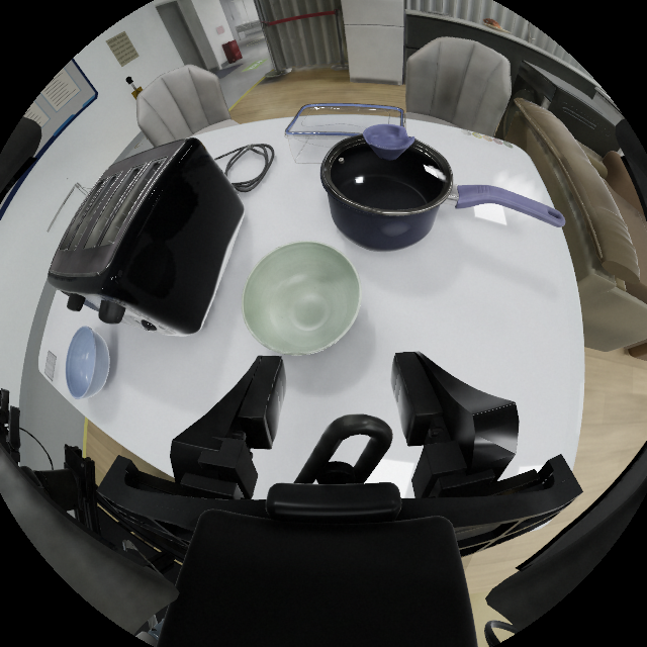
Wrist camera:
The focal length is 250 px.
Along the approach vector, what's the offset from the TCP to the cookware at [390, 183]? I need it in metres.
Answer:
Roughly 0.175 metres
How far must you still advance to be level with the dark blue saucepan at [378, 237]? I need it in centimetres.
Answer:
Roughly 20.5 centimetres
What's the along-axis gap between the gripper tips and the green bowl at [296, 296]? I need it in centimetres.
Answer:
Roughly 19.6 centimetres
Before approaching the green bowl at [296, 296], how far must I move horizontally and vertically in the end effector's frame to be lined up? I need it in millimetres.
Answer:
50 millimetres to the left, then 25 millimetres down
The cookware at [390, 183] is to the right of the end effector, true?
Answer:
Yes
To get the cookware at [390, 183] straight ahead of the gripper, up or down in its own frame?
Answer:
Up
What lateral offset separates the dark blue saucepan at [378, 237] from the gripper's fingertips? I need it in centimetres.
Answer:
5.1 centimetres to the right
